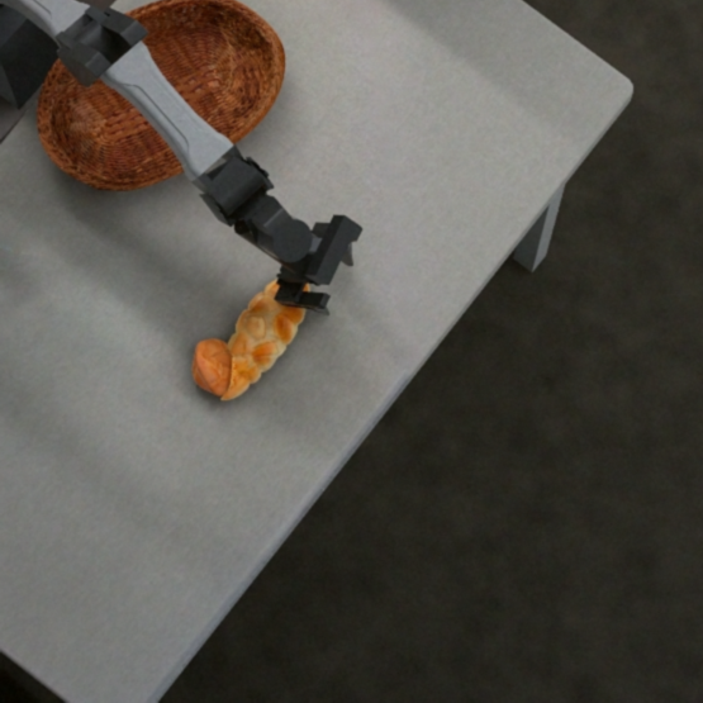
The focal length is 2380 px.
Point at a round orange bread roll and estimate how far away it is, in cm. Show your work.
Location: (208, 364)
Edge pixels: (192, 365), (231, 368)
Apparent size = sqrt((231 - 192)^2 + (368 - 365)^2) = 39 px
Real size: about 5.3 cm
Depth = focal length * real size / apparent size = 2380 * 5.3 / 39 = 323.4 cm
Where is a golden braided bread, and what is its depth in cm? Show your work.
Location: (272, 337)
Edge pixels: (235, 330), (276, 360)
Apparent size = sqrt((276 - 235)^2 + (360 - 330)^2) = 51 px
Real size: about 6.9 cm
Depth = focal length * real size / apparent size = 2380 * 6.9 / 51 = 322.0 cm
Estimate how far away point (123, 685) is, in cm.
311.9
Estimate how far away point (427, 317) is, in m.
3.264
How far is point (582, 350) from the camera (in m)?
4.076
